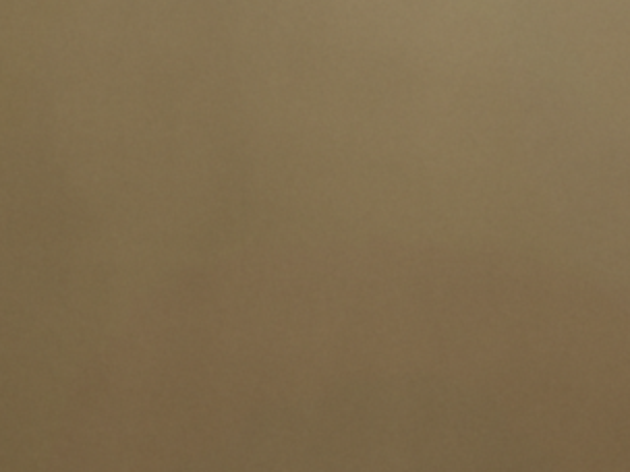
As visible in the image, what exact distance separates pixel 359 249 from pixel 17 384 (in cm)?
2.9

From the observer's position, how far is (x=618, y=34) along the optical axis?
0.463ft

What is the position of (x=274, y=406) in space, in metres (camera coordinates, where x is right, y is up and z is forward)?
(-0.003, -0.013, 0.149)

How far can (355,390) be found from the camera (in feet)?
0.487

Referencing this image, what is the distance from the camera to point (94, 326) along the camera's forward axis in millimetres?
147

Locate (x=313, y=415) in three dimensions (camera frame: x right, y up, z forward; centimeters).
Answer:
(0.0, -1.4, 14.9)

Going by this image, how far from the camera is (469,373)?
0.148m

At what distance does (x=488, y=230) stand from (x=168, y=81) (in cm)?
2.6

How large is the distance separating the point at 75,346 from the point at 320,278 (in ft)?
0.064

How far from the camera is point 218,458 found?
0.492 feet

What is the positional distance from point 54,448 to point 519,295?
1.50 inches

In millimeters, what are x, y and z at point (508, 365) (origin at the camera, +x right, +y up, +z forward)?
(15, -10, 148)

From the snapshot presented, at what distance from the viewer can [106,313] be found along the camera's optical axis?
147mm

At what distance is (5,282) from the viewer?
0.146m

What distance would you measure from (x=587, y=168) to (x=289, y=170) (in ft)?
0.073

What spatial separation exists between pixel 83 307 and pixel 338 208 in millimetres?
21

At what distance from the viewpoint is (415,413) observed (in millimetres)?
149

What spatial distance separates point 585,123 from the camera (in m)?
0.143
